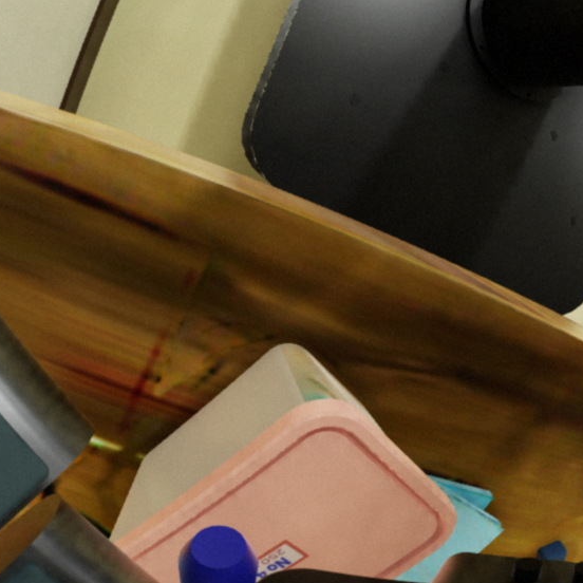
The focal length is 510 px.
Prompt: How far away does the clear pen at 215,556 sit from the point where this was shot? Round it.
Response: 2 inches

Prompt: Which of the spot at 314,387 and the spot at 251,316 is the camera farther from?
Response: the spot at 251,316

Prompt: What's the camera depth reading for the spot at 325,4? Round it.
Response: 20 inches

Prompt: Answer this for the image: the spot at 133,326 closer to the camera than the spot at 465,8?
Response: yes

